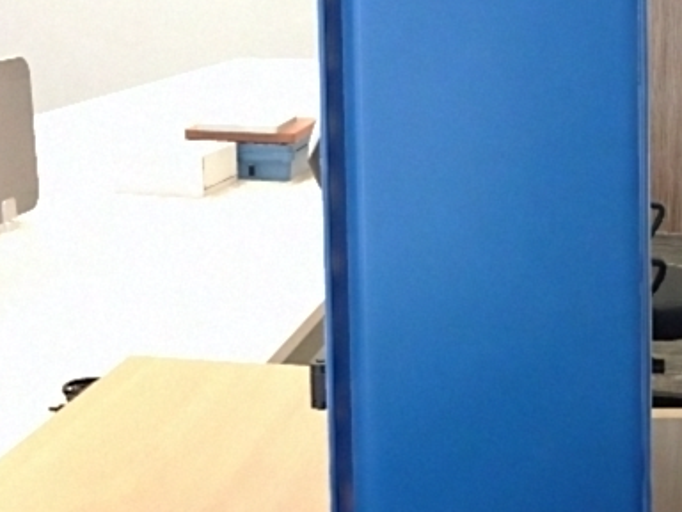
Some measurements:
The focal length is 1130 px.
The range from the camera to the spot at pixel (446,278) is 12.7 centimetres.
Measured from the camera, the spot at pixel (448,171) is 12.5 centimetres away.
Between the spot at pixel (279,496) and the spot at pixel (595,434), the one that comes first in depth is the spot at pixel (595,434).
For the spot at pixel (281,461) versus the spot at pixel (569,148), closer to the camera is the spot at pixel (569,148).
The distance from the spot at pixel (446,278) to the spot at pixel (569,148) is 2.0 centimetres.
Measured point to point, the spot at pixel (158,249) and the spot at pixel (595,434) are 190.9 centimetres apart.
